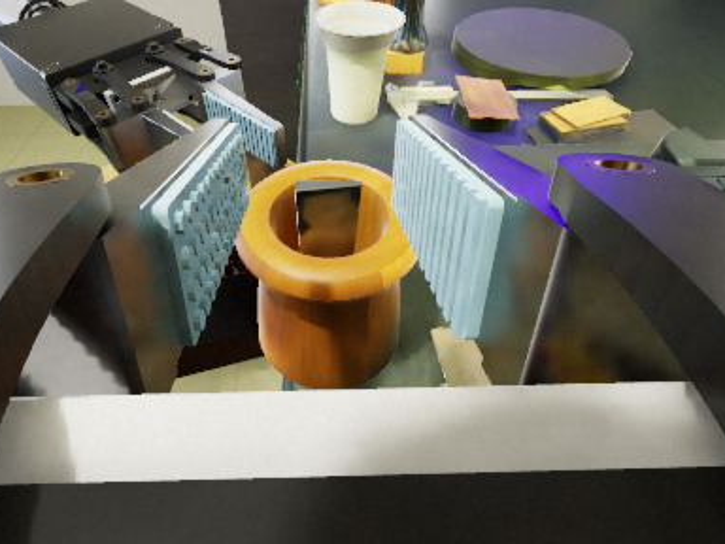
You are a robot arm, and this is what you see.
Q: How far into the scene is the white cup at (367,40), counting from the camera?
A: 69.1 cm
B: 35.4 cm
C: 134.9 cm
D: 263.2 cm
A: B
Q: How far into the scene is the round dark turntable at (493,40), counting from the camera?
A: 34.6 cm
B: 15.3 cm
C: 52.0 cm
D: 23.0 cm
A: C
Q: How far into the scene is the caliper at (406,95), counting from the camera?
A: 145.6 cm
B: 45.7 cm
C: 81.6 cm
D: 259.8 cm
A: B
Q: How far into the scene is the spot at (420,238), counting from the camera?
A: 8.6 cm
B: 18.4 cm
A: A
